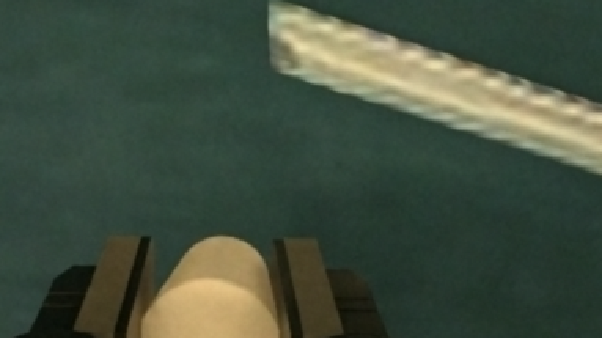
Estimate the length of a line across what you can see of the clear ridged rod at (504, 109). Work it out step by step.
Real span ≈ 1.4 cm
Edges: (494, 141), (515, 77)
Span in the image = √((515 - 494)² + (141 - 77)²) = 67 px
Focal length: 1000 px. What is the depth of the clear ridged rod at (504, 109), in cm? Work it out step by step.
Depth = focal length × real span / span in the image = 1000 × 1.4 / 67 = 20.9 cm
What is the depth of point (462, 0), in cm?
21.3
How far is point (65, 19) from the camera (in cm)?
21.1
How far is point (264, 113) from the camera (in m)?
0.21
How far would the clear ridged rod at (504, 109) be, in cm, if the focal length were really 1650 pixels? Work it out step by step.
Depth = focal length × real span / span in the image = 1650 × 1.4 / 67 = 34.5 cm
